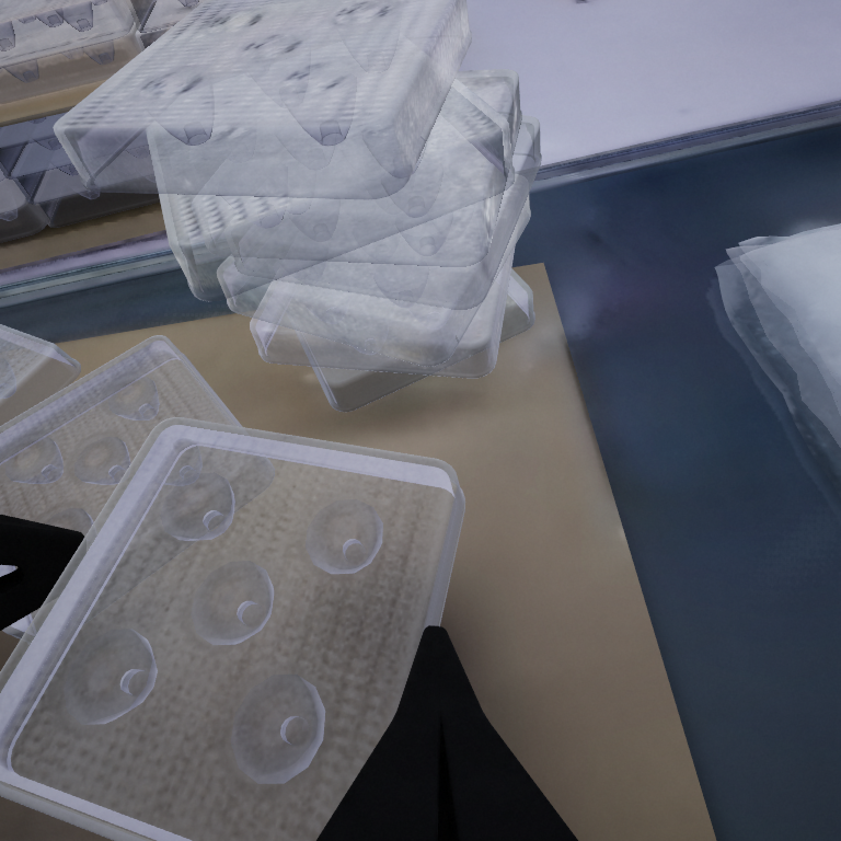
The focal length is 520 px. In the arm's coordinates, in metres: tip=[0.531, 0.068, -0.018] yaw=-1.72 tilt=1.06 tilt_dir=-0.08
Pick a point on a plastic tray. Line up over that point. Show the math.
Plastic tray: at (463, 158)
Where the gripper would land: (451, 675)
Error right in the picture ≈ 0.016 m
Error up in the picture ≈ 0.115 m
Picture right, in the arm's axes = (cos(yaw), sin(yaw)) = (cos(-1.72), sin(-1.72)) = (-0.149, -0.989)
Picture up, in the arm's axes = (-sin(yaw), cos(yaw)) = (0.989, -0.149)
Move = error right × picture right + error up × picture up = 0.016 × (-0.149, -0.989) + 0.115 × (0.989, -0.149) = (0.111, -0.033) m
Target = tip + move = (0.531, 0.068) + (0.111, -0.033) = (0.642, 0.035) m
Length of the move = √(0.111² + (-0.033)²) = 0.116 m
Already lined up (within 0.02 m)? 0.116 ≥ 0.02, so no
